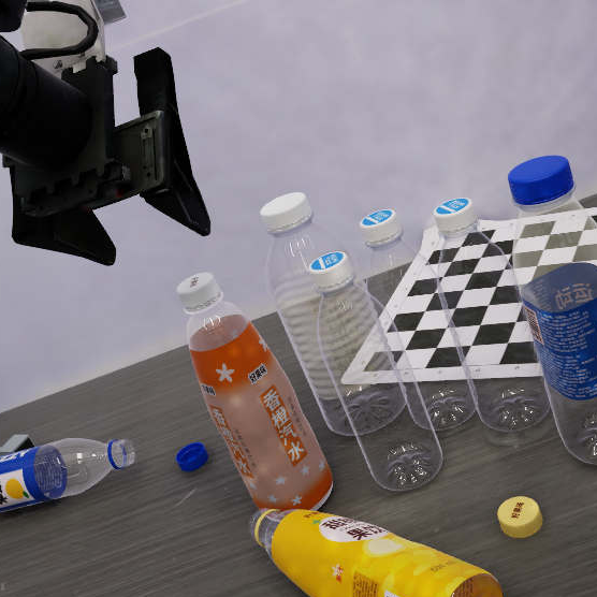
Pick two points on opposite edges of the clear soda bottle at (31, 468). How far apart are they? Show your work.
Real size ≈ 5.6 cm
Edges: (26, 449), (40, 502)
Size in the image = √((40 - 26)² + (502 - 449)²) = 55 px
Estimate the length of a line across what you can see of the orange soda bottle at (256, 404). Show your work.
Real size ≈ 6.9 cm
Edges: (215, 426), (292, 387)
Size in the image = √((292 - 215)² + (426 - 387)²) = 86 px
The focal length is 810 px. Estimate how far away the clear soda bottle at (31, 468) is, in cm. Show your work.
Depth = focal length × real size / size in the image = 810 × 5.6 / 55 = 82.5 cm
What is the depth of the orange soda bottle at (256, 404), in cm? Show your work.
Depth = focal length × real size / size in the image = 810 × 6.9 / 86 = 65.0 cm
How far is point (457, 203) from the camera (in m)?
0.612
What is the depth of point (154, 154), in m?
0.495
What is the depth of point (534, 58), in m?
0.971
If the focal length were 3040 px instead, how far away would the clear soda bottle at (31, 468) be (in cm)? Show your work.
Depth = focal length × real size / size in the image = 3040 × 5.6 / 55 = 309.5 cm
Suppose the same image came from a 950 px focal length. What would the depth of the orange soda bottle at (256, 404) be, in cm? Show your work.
Depth = focal length × real size / size in the image = 950 × 6.9 / 86 = 76.2 cm
